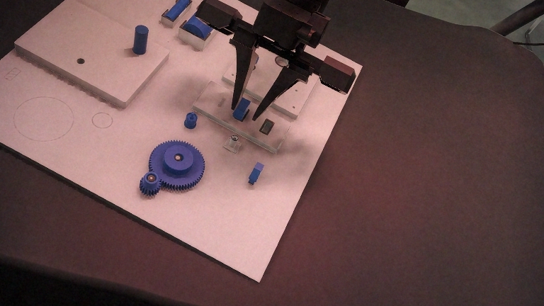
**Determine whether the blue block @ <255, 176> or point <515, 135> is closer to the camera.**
The nearer one is the blue block @ <255, 176>.

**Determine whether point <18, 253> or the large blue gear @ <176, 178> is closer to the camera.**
The nearer one is point <18, 253>.

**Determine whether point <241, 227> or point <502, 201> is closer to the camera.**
The nearer one is point <241, 227>.

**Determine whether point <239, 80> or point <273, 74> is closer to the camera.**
The nearer one is point <239, 80>.

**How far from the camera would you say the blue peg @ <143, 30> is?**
That's 25.4 inches.

